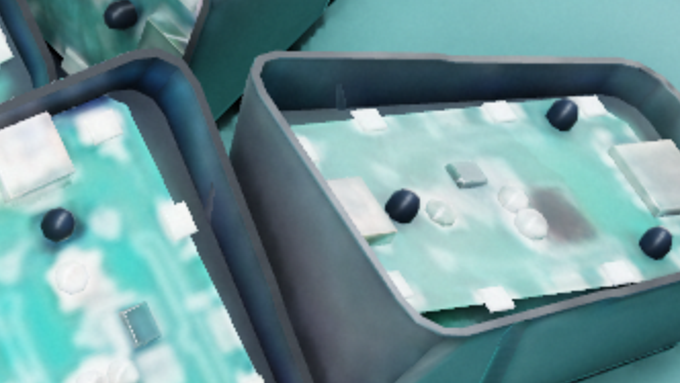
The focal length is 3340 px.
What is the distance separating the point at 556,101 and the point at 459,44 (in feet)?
0.110

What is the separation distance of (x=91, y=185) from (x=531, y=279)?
5.3 centimetres

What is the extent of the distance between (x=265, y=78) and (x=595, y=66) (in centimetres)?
5.2

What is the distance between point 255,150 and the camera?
382mm

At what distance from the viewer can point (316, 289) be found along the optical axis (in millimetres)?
378

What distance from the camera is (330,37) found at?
441 mm

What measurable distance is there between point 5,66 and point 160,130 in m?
0.033

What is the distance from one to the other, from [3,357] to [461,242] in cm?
5.6

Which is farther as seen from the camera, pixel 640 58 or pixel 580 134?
pixel 640 58

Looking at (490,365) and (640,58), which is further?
(640,58)

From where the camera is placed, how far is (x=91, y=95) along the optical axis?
0.383m

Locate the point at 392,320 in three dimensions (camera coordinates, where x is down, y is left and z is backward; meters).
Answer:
(0.014, -0.006, -0.367)

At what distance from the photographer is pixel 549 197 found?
0.402m

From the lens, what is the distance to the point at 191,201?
1.265 ft

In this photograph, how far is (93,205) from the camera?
37.8 centimetres

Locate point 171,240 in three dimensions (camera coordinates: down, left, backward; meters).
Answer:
(0.006, 0.019, -0.380)

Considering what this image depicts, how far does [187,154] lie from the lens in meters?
0.386

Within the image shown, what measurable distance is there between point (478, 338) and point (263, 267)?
26mm

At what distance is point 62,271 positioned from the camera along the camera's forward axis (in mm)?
374

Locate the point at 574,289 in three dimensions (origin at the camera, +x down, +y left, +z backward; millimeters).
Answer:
(12, -27, -391)
